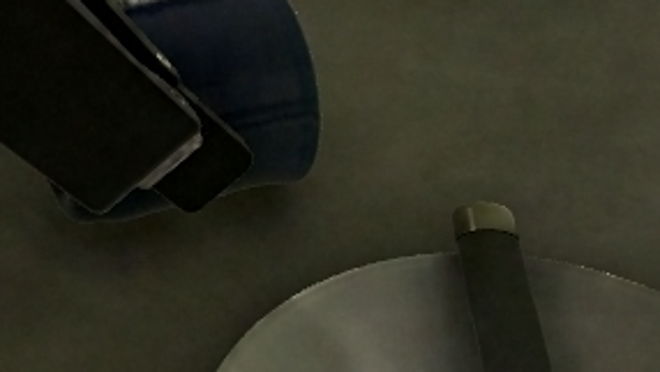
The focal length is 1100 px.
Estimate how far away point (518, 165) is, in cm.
33.8
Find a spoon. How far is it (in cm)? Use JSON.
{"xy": [506, 306], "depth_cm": 24.3}
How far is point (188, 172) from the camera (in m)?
0.253
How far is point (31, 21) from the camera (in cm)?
18.4
